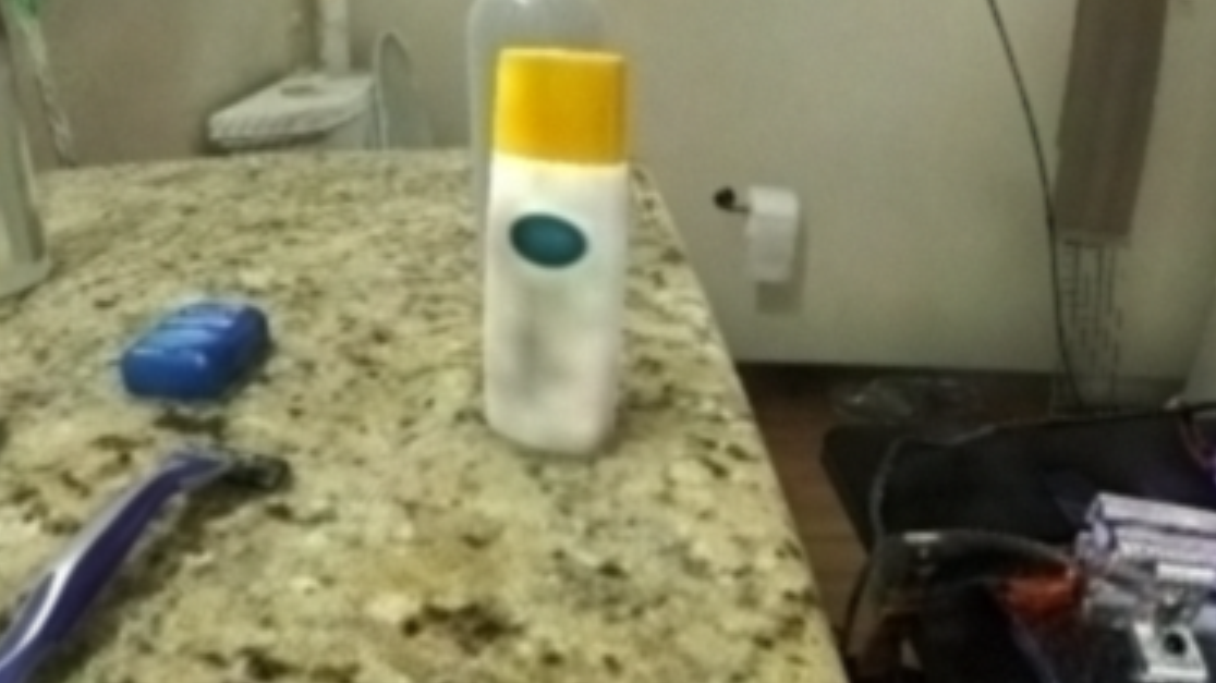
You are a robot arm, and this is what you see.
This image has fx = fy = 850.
Q1. Of the toilet lid located at (x=403, y=96) and the blue dental floss box located at (x=197, y=364), which has the smaller depth?
A1. The blue dental floss box is closer.

Q2. I'd like to know the width of the small bottle located at (x=537, y=400). (Unit: m)
A2. Roughly 0.04 meters.

